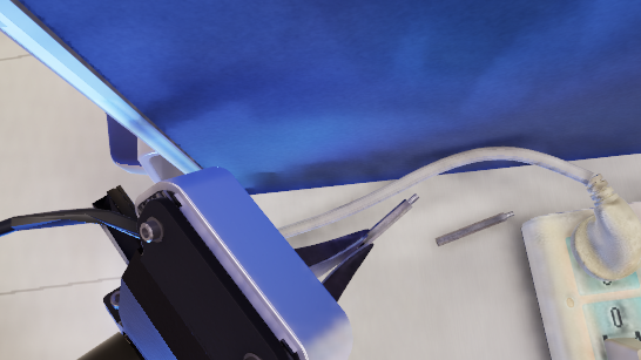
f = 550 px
How far off is the grey hexagonal rod located at [380, 230] from pixel [594, 264]?
Answer:
roughly 11.9 cm
How far off is pixel [625, 196] from pixel [144, 305]?
Answer:
roughly 29.8 cm
How far off is pixel [368, 324] from pixel [316, 311]?
Answer:
roughly 19.8 cm
How far off is pixel [169, 223] from pixel [146, 317]?
Answer:
roughly 3.7 cm
The grey hexagonal rod located at [380, 230] vs pixel [625, 196], which is nearer the lens?
Answer:
the grey hexagonal rod located at [380, 230]
How far back from the lens is pixel [368, 324]?
Answer:
roughly 33.2 cm
I'd like the distance from the camera to pixel [594, 264].
Answer:
roughly 29.1 cm
Estimate the distance from the camera to pixel [169, 223].
Answer:
roughly 14.3 cm
